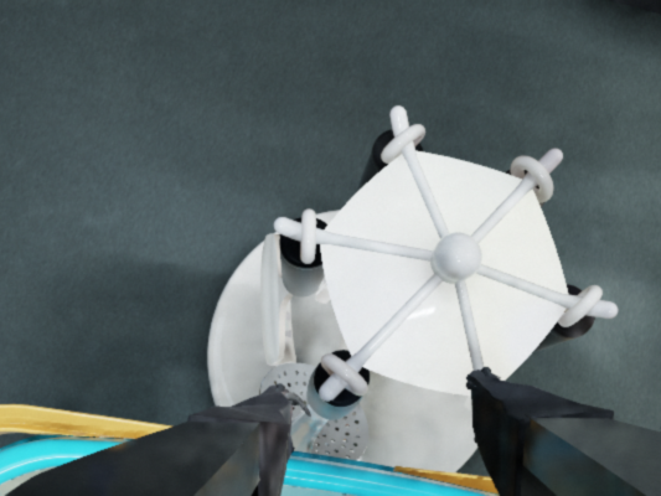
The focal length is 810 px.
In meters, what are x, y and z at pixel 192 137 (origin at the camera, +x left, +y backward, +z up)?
(0.068, -0.405, 0.055)

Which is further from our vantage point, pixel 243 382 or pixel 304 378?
pixel 243 382

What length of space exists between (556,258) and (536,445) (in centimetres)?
8.5

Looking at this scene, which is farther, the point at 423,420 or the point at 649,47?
the point at 649,47

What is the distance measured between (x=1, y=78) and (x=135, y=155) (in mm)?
76

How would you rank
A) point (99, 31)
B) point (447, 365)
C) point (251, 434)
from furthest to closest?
1. point (99, 31)
2. point (447, 365)
3. point (251, 434)

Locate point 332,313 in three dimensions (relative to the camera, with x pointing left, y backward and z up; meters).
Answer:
(-0.001, -0.378, -0.030)

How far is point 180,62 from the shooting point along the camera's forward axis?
0.414 m

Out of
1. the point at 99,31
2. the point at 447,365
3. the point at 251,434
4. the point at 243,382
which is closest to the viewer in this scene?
the point at 251,434

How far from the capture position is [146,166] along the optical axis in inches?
15.73

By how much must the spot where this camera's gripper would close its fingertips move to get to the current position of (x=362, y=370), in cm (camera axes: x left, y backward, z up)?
(0.3, -4.0, 0.0)

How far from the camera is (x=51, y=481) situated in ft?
0.307

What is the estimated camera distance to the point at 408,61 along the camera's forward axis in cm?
42.5

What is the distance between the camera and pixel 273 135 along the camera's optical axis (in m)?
0.409

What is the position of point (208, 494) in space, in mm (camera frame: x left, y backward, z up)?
(14, -95, -29)

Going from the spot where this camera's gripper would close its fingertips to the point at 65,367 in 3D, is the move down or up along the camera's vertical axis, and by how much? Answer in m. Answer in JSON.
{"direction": "down", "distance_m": 0.025}

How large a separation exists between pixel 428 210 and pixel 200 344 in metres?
0.213

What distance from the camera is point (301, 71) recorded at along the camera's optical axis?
418 millimetres

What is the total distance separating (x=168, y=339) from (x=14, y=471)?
0.468ft

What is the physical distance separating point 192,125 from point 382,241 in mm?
237

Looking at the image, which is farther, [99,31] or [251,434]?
[99,31]

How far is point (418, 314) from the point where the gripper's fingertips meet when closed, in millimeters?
34

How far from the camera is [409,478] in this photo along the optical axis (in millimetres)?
253

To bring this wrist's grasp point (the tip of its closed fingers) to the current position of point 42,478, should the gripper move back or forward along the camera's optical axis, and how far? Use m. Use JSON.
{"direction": "back", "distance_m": 0.063}

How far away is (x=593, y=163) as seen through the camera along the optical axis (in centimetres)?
41.9

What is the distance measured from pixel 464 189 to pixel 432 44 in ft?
0.817

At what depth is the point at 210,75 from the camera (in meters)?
0.414
